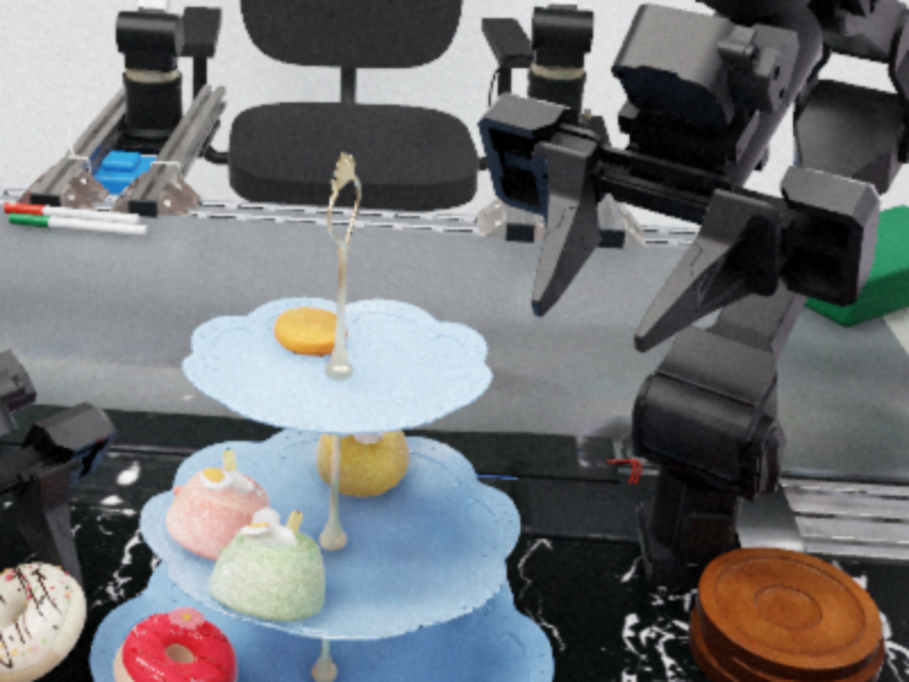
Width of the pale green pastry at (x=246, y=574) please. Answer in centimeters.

I'd put it at 5.1cm.

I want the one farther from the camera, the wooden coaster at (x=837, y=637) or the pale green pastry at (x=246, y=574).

Looks like the wooden coaster.

